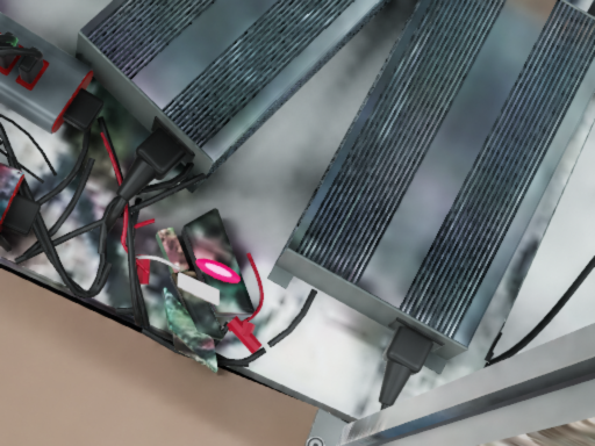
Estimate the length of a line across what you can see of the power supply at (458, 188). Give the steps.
Physical span: about 12.7 cm
Opposite edges: (347, 129), (527, 226)
Span in pixels = sqrt((527 - 347)^2 + (226 - 129)^2) = 204 px
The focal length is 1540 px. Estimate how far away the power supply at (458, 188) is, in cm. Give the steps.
Depth = focal length * physical span / span in pixels = 1540 * 12.7 / 204 = 95.9 cm
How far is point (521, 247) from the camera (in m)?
1.005
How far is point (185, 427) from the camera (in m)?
0.939
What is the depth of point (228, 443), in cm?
94.1
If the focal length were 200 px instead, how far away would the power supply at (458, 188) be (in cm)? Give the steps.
Depth = focal length * physical span / span in pixels = 200 * 12.7 / 204 = 12.5 cm
